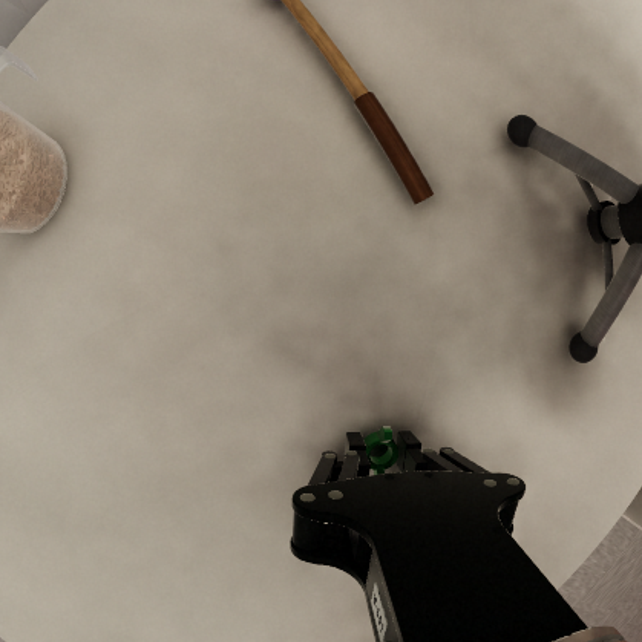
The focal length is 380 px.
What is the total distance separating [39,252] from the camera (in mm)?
166

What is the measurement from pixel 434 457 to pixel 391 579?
0.086m

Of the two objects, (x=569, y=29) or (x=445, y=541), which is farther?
(x=569, y=29)

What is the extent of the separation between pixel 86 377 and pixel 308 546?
0.474 ft

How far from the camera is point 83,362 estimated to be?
0.175 m

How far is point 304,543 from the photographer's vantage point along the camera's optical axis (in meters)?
0.117

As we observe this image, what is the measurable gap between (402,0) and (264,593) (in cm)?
38.1

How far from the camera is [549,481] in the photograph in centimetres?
20.5

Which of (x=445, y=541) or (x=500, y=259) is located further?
(x=500, y=259)

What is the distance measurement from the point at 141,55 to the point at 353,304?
184mm

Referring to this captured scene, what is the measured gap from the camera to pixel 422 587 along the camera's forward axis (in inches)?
2.98

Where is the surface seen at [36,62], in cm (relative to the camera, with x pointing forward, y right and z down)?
(15.0, -18.3, -16.5)

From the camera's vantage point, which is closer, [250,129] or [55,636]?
[250,129]

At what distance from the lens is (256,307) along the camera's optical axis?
0.179 meters

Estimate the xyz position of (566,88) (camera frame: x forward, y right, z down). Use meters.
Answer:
(0.178, 0.166, -0.149)

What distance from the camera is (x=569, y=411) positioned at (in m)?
0.200

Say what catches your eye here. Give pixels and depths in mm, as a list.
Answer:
- wing nut [388,458]: 184 mm
- clear grain cup [28,166]: 124 mm
- mallet [373,112]: 160 mm

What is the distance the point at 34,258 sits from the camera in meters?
0.166
